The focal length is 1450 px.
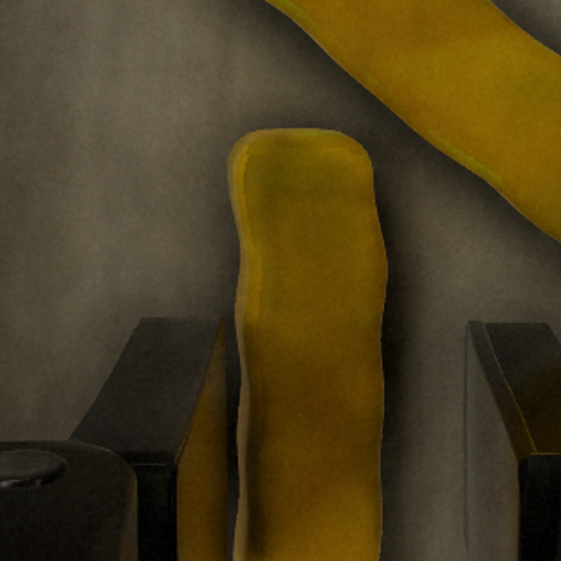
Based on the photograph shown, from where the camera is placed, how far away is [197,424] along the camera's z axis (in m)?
0.096

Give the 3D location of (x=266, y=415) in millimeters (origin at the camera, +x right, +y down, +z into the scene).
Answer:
(-1, 11, 121)

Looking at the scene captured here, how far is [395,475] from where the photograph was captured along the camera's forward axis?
5.30 inches

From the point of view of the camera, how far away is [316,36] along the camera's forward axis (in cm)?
11.5

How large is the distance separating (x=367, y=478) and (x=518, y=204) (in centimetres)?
2.6

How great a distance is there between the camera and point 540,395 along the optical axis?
3.91 inches

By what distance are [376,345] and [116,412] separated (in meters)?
0.033

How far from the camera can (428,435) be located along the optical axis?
0.438 ft

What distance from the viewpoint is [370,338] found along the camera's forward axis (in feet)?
0.396

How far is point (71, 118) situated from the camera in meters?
0.124

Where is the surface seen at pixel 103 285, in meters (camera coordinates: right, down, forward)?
(-0.015, 0.000, 0.128)

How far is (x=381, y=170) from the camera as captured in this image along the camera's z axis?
5.05 inches

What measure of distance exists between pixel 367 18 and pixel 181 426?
0.039 m
